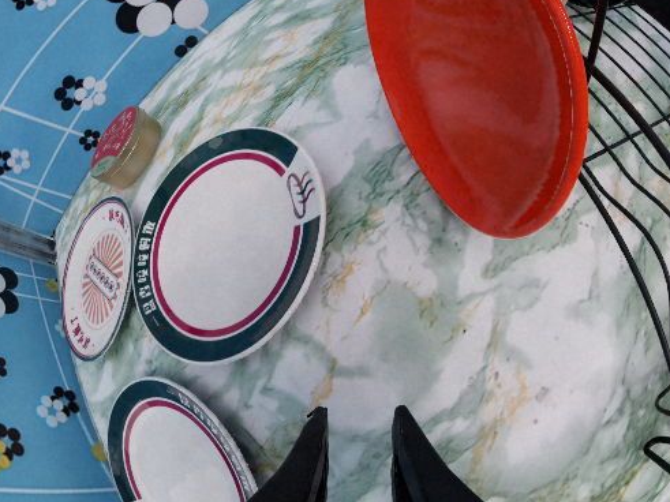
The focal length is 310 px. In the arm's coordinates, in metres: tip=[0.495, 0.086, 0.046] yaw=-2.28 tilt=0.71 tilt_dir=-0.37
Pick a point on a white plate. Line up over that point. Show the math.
White plate: pixel (261, 246)
Where the gripper would land: (395, 389)
Error right in the picture ≈ -0.086 m
Error up in the picture ≈ 0.088 m
Picture right, in the arm's axes = (cos(yaw), sin(yaw)) = (cos(-2.28), sin(-2.28)) = (-0.651, -0.759)
Picture up, in the arm's axes = (-sin(yaw), cos(yaw)) = (0.759, -0.651)
Move = error right × picture right + error up × picture up = -0.086 × (-0.651, -0.759) + 0.088 × (0.759, -0.651) = (0.123, 0.008) m
Target = tip + move = (0.495, 0.086) + (0.123, 0.008) = (0.618, 0.094) m
Length of the move = √(0.123² + 0.008²) = 0.123 m
Lined up before the move (within 0.02 m)? 0.123 ≥ 0.02, so no
